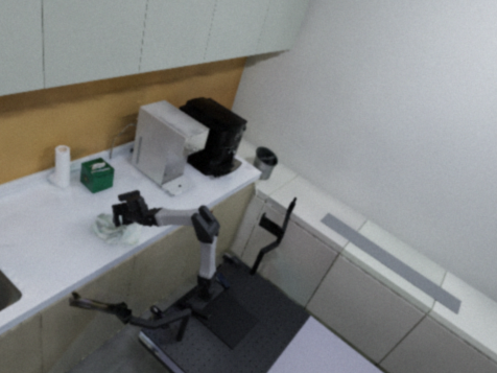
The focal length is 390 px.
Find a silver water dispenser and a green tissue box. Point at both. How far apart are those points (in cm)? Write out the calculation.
Silver water dispenser: at (164, 136), depth ≈ 198.6 cm
Green tissue box: at (100, 178), depth ≈ 194.4 cm
Offset in the image plane ≈ 37.3 cm
Depth offset = 198.6 − 194.4 = 4.2 cm
Distance = √(offset in the image plane² + depth offset²) = √(37.3² + 4.2²) = 37.5 cm
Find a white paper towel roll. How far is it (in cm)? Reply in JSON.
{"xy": [64, 175], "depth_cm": 188.2}
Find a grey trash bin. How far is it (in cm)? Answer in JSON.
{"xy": [266, 159], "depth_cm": 272.7}
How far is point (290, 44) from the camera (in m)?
2.557
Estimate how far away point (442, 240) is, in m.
2.542
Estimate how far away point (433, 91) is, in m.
2.253
